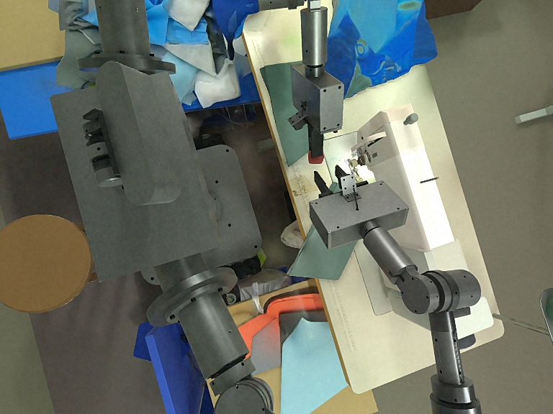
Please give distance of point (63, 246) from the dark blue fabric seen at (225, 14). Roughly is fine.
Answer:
It comes to 89 cm.
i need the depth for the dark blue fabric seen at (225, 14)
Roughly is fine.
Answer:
The depth is 88 cm.
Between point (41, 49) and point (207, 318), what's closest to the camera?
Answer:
That would be point (207, 318).
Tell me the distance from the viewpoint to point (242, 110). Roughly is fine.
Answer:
138 cm, roughly.
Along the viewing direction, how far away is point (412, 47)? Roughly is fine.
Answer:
It's roughly 93 cm from the lens.
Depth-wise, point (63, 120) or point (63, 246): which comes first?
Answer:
Point (63, 120).
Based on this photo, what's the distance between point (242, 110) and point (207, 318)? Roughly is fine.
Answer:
Roughly 107 cm.
